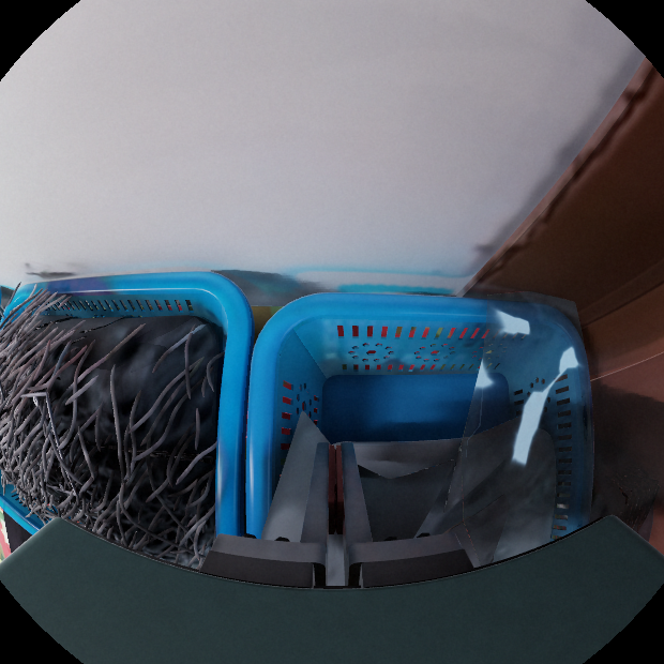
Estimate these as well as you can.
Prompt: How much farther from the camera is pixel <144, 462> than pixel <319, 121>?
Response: 3.3cm

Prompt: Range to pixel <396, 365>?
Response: 18.8cm

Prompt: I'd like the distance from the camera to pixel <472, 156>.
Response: 9.0cm

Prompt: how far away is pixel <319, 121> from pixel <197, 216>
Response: 8.1cm

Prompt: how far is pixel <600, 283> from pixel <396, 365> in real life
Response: 14.8cm

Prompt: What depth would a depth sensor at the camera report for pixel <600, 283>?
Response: 11.8cm

